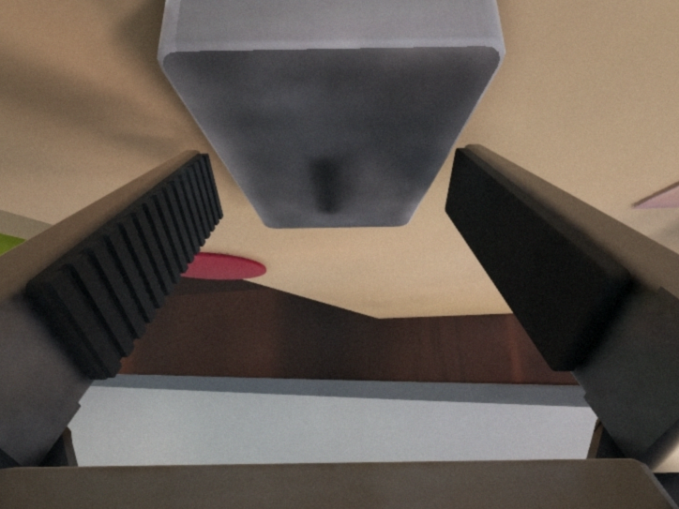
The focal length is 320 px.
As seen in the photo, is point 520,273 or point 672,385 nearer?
point 672,385

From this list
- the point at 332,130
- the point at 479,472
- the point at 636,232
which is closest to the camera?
the point at 479,472

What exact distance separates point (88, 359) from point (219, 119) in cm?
5.1

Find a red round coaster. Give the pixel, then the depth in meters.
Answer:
(208,268), 0.262 meters

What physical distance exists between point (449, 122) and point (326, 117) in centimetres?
2.7

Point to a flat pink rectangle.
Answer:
[677,193]

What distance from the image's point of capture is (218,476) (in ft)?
0.069

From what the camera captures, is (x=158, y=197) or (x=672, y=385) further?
(x=158, y=197)

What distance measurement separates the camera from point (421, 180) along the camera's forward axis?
0.314ft

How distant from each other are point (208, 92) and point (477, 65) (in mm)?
49

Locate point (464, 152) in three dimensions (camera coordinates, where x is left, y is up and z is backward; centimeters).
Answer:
(-3.5, 2.8, -8.8)

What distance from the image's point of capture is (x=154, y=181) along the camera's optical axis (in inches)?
2.81

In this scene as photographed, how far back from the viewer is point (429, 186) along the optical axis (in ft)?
0.325

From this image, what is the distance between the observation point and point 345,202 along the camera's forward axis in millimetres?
110

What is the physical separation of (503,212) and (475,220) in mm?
14

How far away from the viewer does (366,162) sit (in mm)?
86

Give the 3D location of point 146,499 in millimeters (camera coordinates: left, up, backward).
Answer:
(12, -16, -20)

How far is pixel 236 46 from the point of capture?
52 mm

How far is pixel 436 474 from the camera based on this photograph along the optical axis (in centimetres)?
2.1
